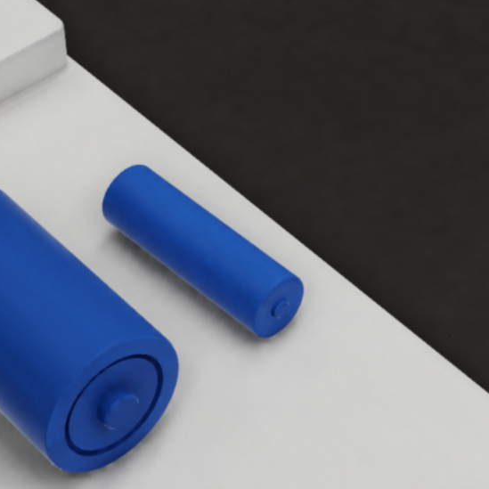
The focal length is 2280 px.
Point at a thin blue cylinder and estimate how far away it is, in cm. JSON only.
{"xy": [137, 214], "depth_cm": 49.6}
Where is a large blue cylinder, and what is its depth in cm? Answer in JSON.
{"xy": [108, 395], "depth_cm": 44.9}
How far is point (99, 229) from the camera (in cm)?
51.1
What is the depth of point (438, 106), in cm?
55.3
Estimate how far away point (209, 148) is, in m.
0.54
